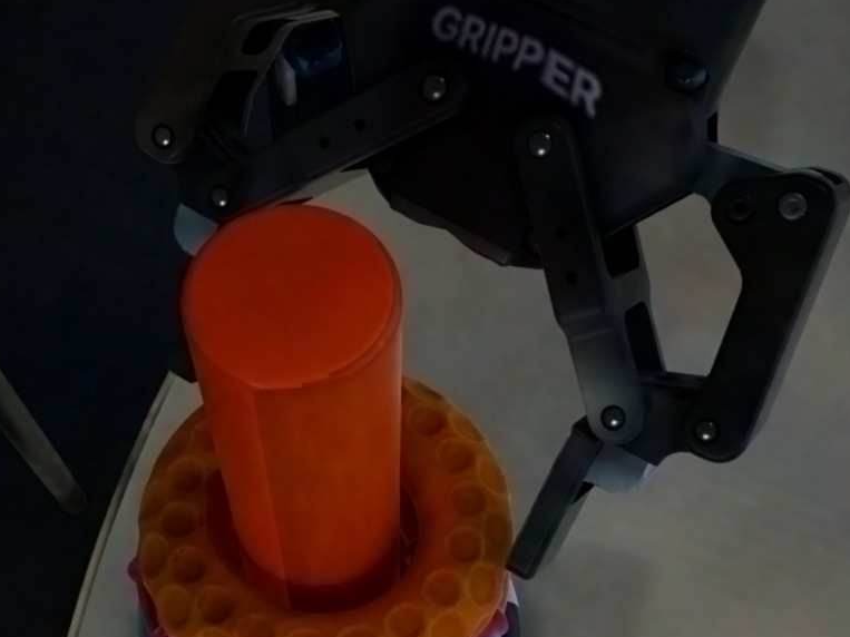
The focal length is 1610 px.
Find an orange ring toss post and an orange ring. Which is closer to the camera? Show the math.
Orange ring toss post: pixel (332, 376), depth ≈ 28.4 cm
Orange ring: pixel (450, 542), depth ≈ 37.0 cm
Comparison: 28.4 < 37.0
Answer: orange ring toss post
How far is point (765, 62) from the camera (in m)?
0.56
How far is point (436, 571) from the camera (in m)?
0.37
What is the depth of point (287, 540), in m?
0.35
